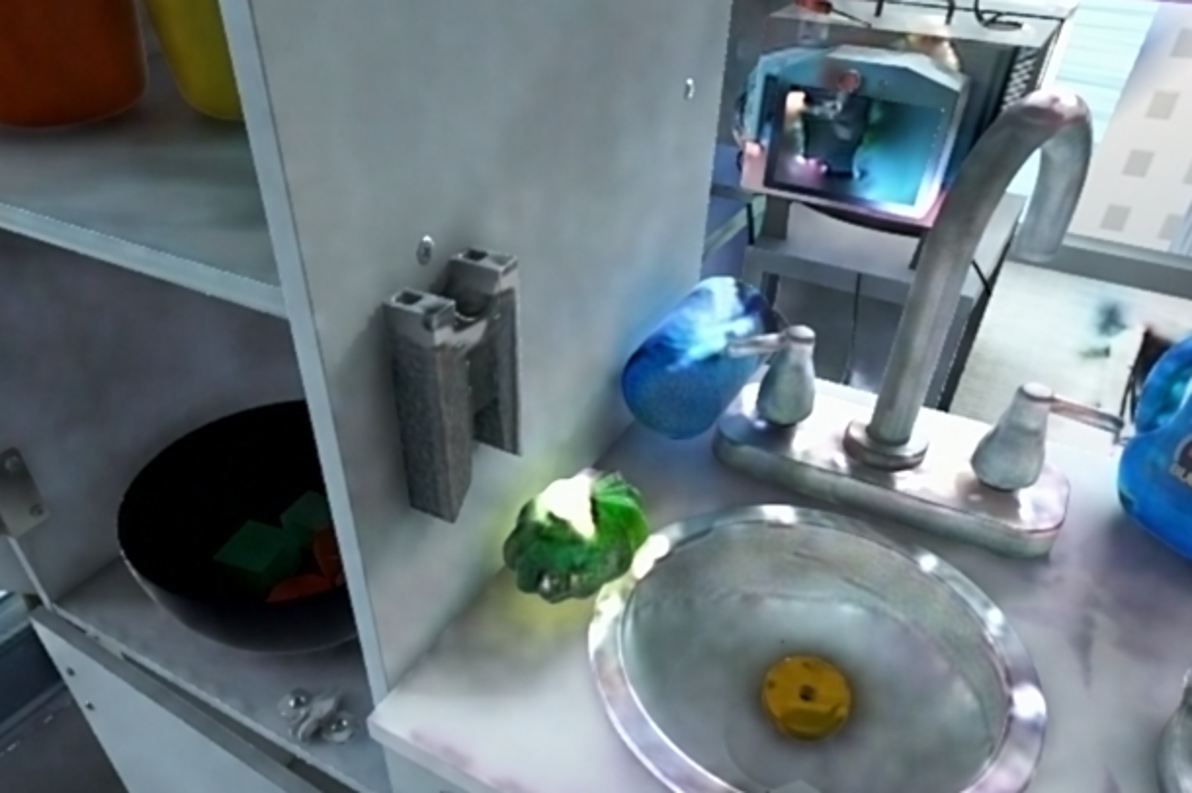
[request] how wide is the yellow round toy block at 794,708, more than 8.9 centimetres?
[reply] no
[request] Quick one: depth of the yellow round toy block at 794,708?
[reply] 36.6 centimetres
